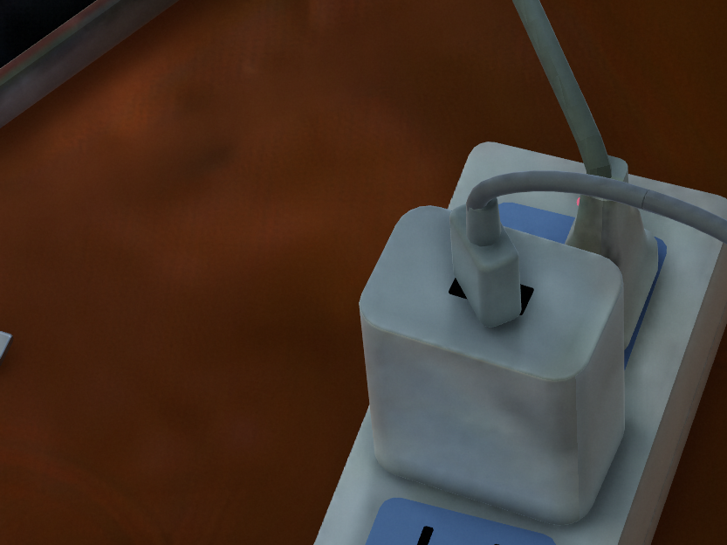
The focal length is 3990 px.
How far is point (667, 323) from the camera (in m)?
0.711
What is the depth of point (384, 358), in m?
0.663
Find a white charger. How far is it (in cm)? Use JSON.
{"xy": [547, 367], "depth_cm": 65.1}
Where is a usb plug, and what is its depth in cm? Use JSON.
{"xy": [487, 267], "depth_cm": 64.1}
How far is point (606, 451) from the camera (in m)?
0.686
